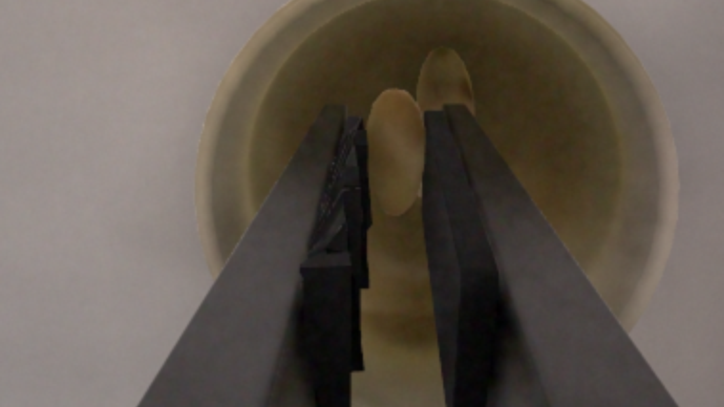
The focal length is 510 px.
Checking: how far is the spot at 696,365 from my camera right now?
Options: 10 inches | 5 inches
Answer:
5 inches
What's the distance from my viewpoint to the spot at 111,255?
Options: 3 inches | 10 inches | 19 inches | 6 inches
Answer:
6 inches
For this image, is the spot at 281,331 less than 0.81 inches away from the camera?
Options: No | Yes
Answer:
No
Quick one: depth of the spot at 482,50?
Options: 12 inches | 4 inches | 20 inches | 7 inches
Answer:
4 inches
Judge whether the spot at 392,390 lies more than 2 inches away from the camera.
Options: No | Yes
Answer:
Yes
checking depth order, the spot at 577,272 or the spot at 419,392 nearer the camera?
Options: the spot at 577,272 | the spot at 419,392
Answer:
the spot at 577,272
